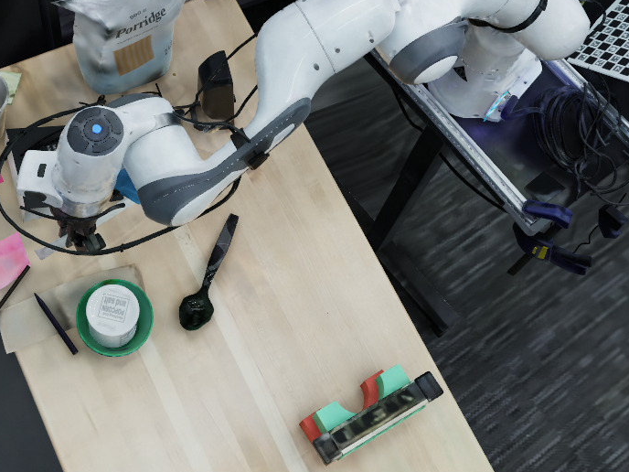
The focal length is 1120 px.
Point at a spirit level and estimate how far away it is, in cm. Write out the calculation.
Location: (359, 428)
Endpoints: (317, 454), (436, 381)
Span in the image = sqrt((436 - 317)**2 + (454 - 381)**2) = 140 px
Physical span ~ 21.4 cm
Depth = focal length * physical span / span in the image = 1120 * 21.4 / 140 = 171.2 cm
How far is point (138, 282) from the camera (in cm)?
178.7
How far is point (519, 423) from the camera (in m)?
2.763
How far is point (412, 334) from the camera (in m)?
1.789
